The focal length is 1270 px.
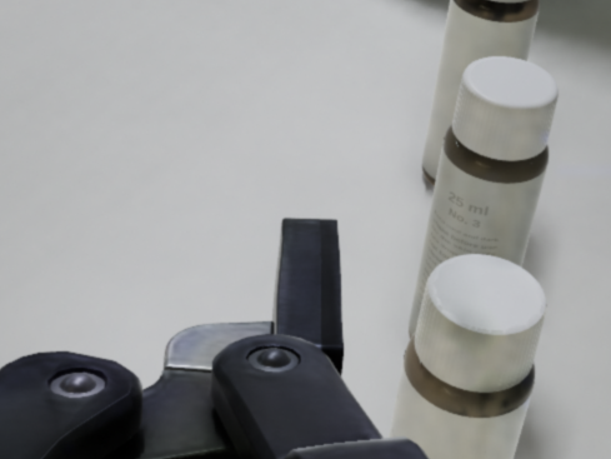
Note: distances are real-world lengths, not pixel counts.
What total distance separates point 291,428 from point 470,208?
0.570 ft

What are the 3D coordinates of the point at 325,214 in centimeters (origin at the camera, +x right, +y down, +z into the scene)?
(0.6, -0.4, 35.7)

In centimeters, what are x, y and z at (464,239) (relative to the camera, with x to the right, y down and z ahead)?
(3.6, 0.2, 28.6)

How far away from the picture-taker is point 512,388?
8.73 inches

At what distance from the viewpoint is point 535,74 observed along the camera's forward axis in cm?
27.5

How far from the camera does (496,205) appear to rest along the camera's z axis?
0.914 feet

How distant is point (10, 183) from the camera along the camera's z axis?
35.5 cm

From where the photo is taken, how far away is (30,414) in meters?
0.11

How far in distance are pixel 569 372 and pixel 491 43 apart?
0.09 m

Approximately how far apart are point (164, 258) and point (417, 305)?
7.1 centimetres

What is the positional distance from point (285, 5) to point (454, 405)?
0.25 metres

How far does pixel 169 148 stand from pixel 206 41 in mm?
61

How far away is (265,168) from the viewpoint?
371 millimetres

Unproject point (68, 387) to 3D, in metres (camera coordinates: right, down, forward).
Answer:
(-0.022, 0.014, 0.117)

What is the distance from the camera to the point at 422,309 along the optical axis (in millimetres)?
221

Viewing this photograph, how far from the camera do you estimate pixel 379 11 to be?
448 millimetres

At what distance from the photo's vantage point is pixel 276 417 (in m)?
0.11
